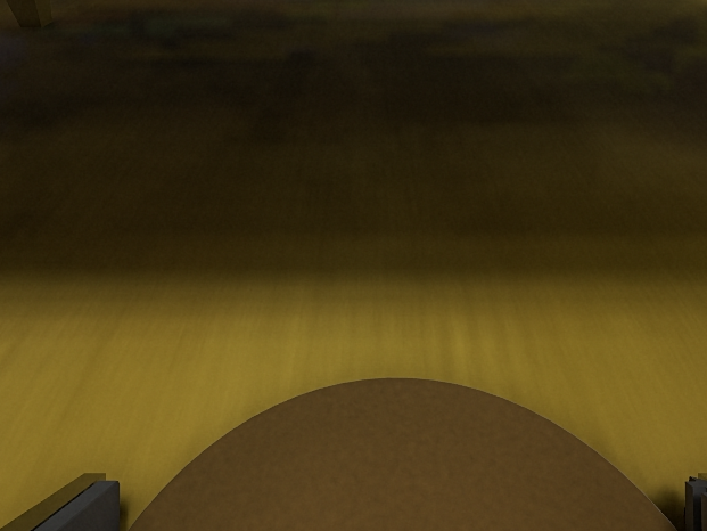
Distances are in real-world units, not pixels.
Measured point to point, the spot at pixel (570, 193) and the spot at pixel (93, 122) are 19.3 cm apart.
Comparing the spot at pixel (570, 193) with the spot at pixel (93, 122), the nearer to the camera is the spot at pixel (570, 193).
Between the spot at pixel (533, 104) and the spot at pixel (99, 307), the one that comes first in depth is the spot at pixel (99, 307).
